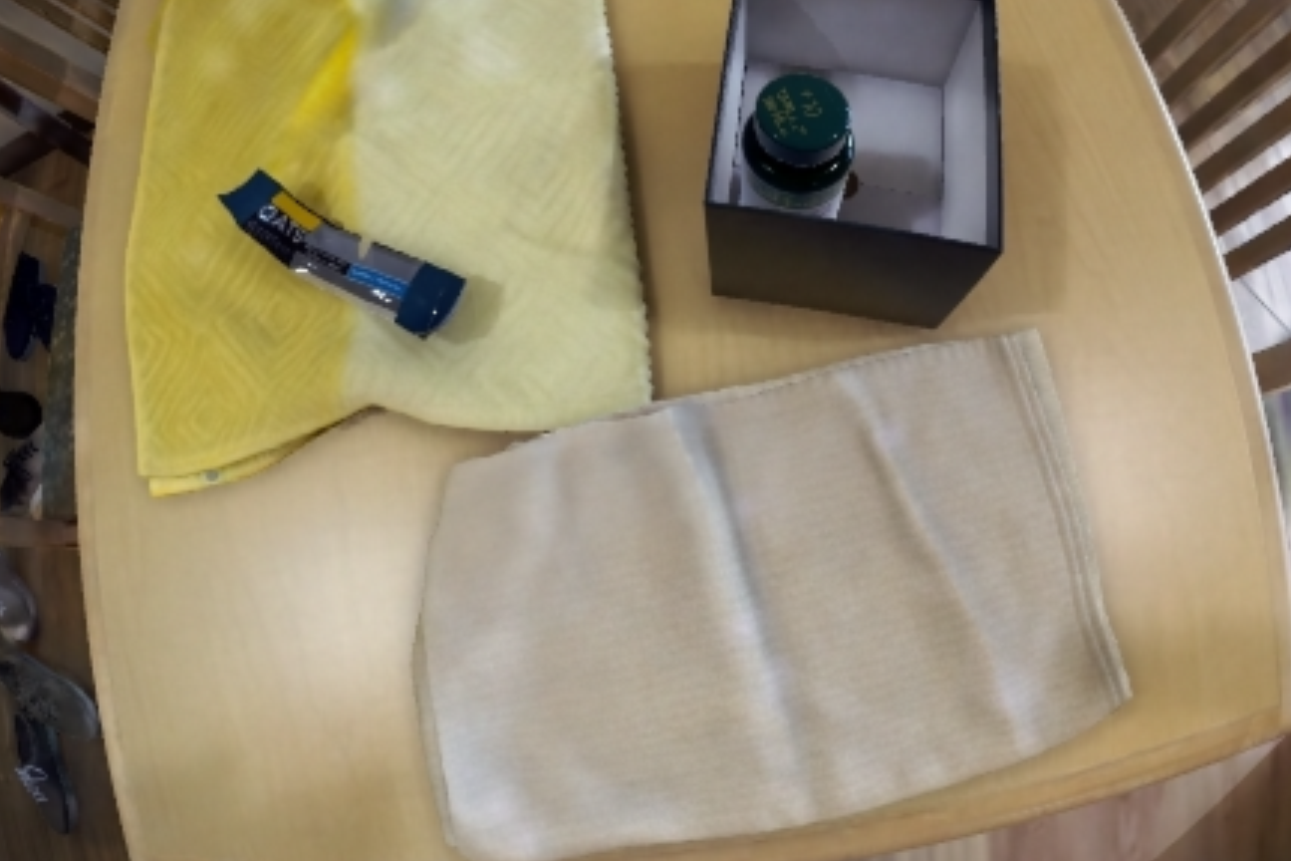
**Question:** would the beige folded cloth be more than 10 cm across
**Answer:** Yes.

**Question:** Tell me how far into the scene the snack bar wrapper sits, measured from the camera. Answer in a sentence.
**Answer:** From where the picture was taken, the snack bar wrapper is about 38.8 cm away.

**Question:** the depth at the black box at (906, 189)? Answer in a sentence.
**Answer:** The distance between the camera and the black box at (906, 189) comes out to 38.6 cm.

